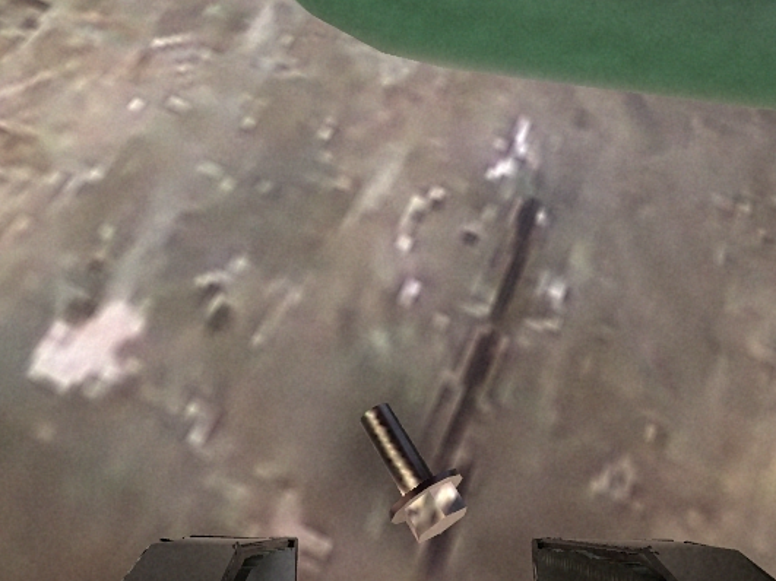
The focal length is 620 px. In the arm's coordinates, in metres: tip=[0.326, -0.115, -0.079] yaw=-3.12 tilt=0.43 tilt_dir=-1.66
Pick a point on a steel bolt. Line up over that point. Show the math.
Steel bolt: at (428, 491)
Going straight down, the gripper lands at: (401, 551)
Gap right in the picture ~ 0.003 m
Gap up in the picture ~ 0.007 m
Picture right, in the arm's axes = (cos(yaw), sin(yaw)) = (cos(-3.12), sin(-3.12)) = (-1.000, -0.022)
Picture up, in the arm's axes = (-sin(yaw), cos(yaw)) = (0.022, -1.000)
Move = gap right * picture right + gap up * picture up = 0.003 * (-1.000, -0.022) + 0.007 * (0.022, -1.000) = (-0.003, -0.007) m
New position = tip + move = (0.326, -0.115) + (-0.003, -0.007) = (0.323, -0.122) m
Length of the move = sqrt((-0.003)**2 + (-0.007)**2) = 0.008 m
Already lined up (within 0.02 m)? 0.008 < 0.02, so yes
